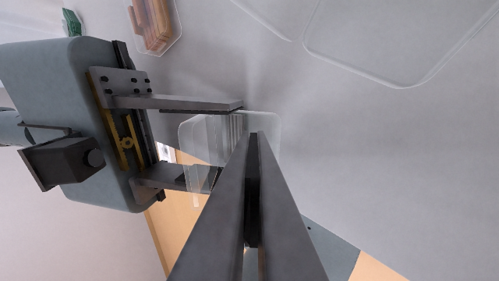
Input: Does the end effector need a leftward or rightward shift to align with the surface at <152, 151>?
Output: left
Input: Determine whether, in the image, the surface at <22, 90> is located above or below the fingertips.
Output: above
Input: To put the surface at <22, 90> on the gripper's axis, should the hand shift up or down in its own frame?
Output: up
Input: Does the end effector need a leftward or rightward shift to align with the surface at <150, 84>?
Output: left
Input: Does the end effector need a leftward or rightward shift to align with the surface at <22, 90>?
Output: left
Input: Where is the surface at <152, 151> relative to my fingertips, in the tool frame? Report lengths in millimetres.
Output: 104 left, 20 down and 47 forward
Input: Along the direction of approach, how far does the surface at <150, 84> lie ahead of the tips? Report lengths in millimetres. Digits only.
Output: 112
